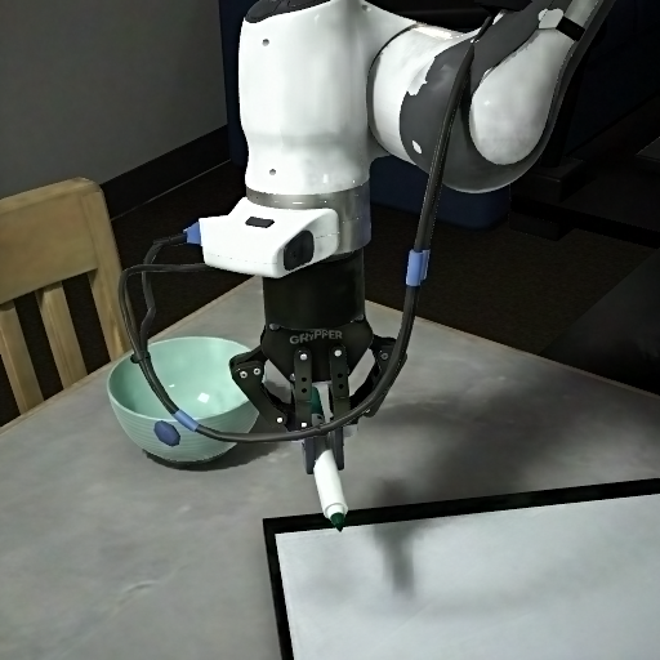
As for the marker near [329, 494] and the spot at [81, 539], the farther away is the spot at [81, 539].
Ranking the spot at [592, 143] and the spot at [137, 503] by depth, the farther comes out as the spot at [592, 143].
The nearer to the camera, of the spot at [603, 610] and the spot at [585, 226], is the spot at [603, 610].
From the camera's viewpoint, the closer of the spot at [284, 602] and the spot at [30, 218] is the spot at [284, 602].
The direct distance between the marker near [329, 494] and the spot at [81, 539] works out to 282 mm.
The distance separating the spot at [585, 226] and the spot at [592, 143] is roughly 252 mm.
